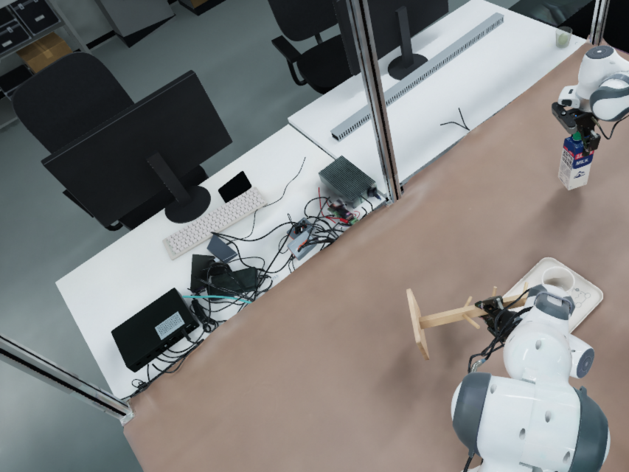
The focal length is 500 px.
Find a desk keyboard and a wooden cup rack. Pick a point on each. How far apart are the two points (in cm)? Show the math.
Desk keyboard: at (200, 232), depth ≈ 200.4 cm
Wooden cup rack: at (426, 324), depth ≈ 138.9 cm
Gap in the image plane ≈ 87.6 cm
Depth gap = 200.4 − 138.9 = 61.5 cm
Straight-line distance = √(gap in the image plane² + depth gap²) = √(87.6² + 61.5²) = 107.0 cm
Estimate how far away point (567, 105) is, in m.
1.499
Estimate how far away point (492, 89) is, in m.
2.224
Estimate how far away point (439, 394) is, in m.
1.458
